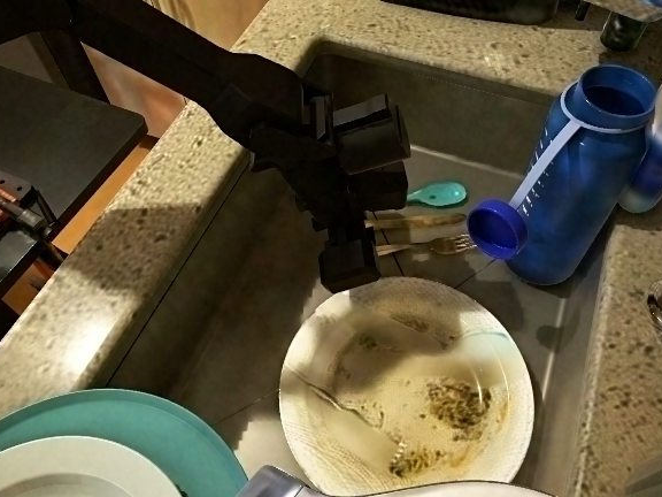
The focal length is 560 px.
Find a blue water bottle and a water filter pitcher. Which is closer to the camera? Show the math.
Blue water bottle: at (580, 180), depth ~ 52.6 cm
Water filter pitcher: at (281, 480), depth ~ 19.4 cm
Compare the depths: 19.4 < 52.6
Answer: water filter pitcher
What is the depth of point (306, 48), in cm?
69.5
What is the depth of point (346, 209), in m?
0.595
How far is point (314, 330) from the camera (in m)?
0.634
